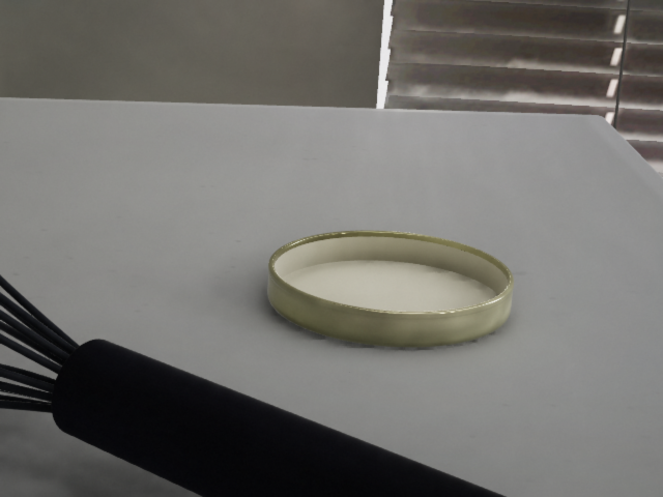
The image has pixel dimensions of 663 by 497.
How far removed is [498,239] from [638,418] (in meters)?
0.132

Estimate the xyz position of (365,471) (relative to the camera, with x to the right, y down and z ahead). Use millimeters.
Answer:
(6, 42, 346)

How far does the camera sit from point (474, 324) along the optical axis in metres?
0.478

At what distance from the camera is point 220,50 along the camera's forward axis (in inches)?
43.24

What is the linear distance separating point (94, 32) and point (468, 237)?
1.867ft

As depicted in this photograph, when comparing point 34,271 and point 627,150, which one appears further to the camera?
point 627,150

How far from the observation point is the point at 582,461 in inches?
16.30

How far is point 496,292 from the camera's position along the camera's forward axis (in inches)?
20.16

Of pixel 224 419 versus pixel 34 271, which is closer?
pixel 224 419

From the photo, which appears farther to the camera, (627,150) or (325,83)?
(325,83)

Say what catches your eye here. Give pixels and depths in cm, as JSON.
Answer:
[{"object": "black whisk", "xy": [217, 418], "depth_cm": 36.2}, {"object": "round jar lid", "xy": [412, 312], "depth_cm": 46.9}]

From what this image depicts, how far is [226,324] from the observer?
480mm

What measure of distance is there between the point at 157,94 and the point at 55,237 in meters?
0.572

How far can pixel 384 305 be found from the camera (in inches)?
19.51

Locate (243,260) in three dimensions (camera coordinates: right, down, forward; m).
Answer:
(-0.025, 0.003, 0.529)

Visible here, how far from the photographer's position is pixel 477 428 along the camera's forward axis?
0.428m

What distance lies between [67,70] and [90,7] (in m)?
0.040

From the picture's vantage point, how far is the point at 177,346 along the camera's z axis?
0.464 meters
